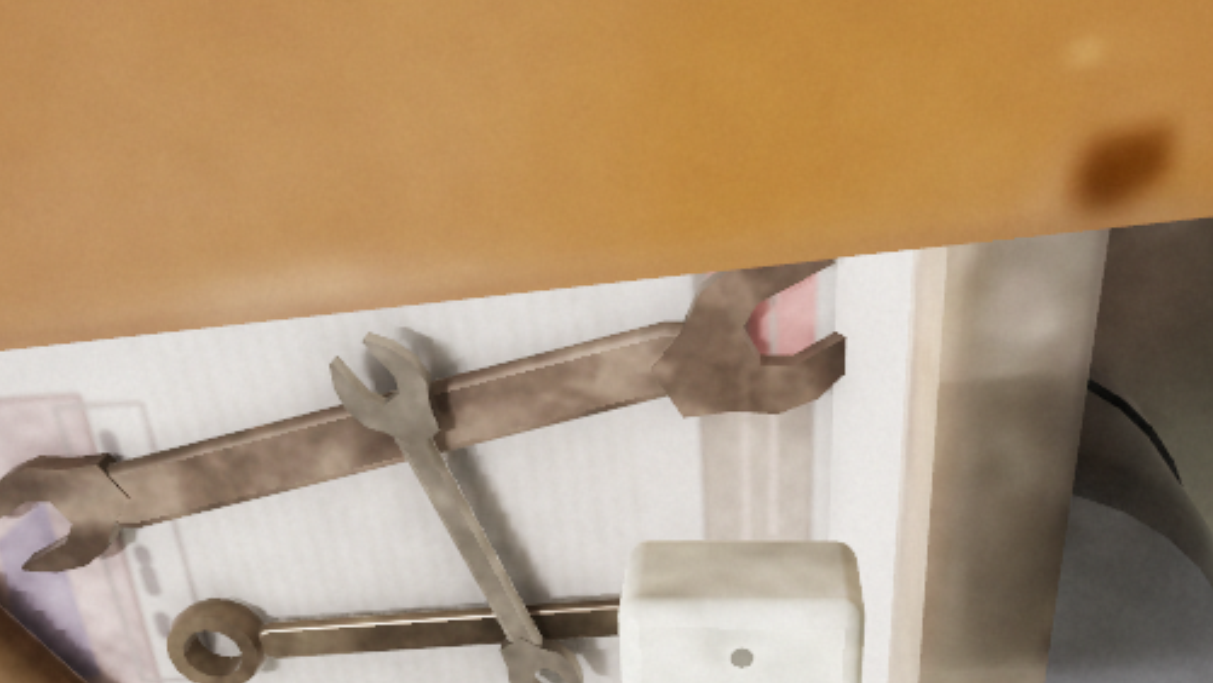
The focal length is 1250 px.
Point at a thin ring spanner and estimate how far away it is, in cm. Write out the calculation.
Location: (357, 626)
Endpoints: (167, 644), (500, 644)
Apparent span = 500 - 167 = 333 px
Actual span ≈ 7.2 cm
Depth = focal length · actual span / apparent span = 1250 · 7.2 / 333 = 27.0 cm
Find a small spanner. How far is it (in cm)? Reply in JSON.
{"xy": [524, 659], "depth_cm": 27.2}
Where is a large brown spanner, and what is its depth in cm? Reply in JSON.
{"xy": [589, 376], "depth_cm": 24.4}
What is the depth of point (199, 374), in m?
0.250
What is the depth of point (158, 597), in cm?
27.6
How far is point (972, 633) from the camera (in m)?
0.200
